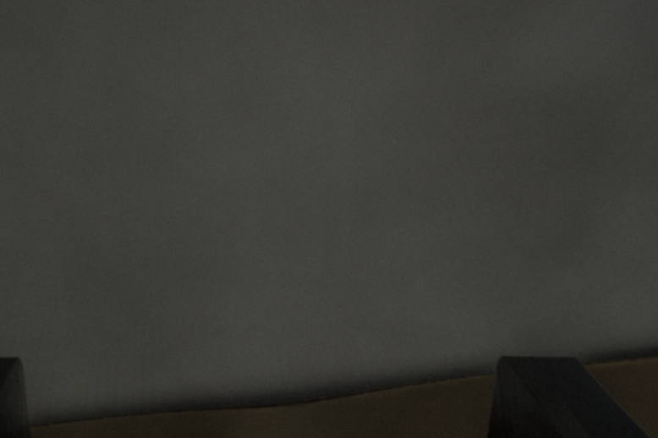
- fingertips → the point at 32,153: 7cm
